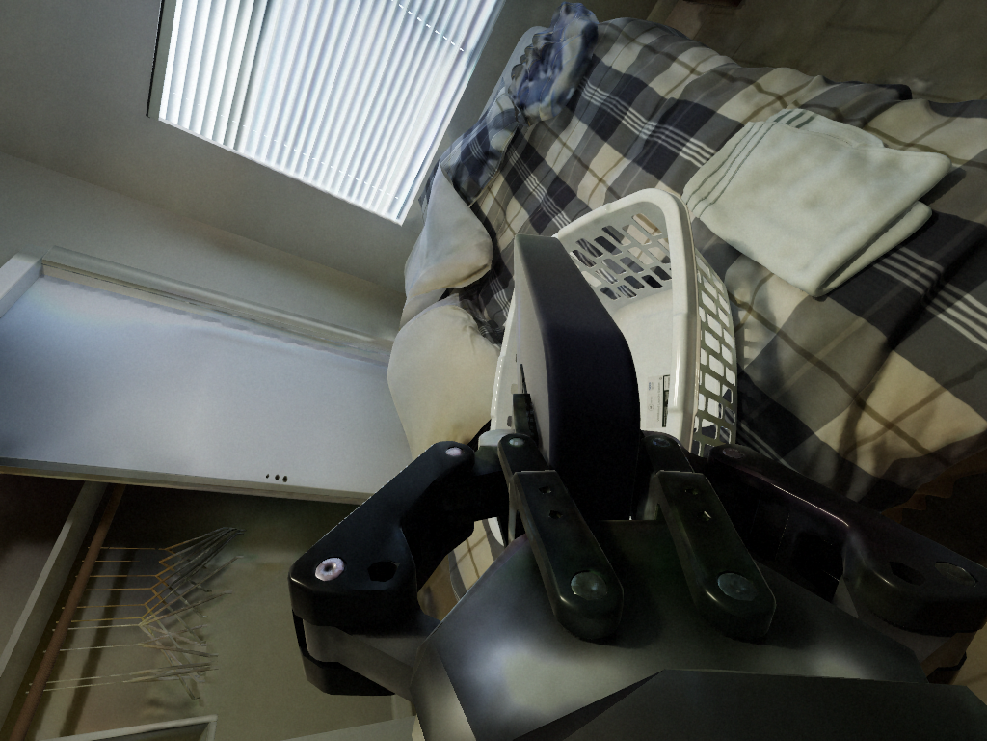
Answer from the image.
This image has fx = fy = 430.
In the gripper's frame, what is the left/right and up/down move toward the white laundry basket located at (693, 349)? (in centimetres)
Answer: 22.8 cm to the right, 8.4 cm down
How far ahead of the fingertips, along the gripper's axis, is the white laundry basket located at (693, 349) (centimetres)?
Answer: 36.6 cm
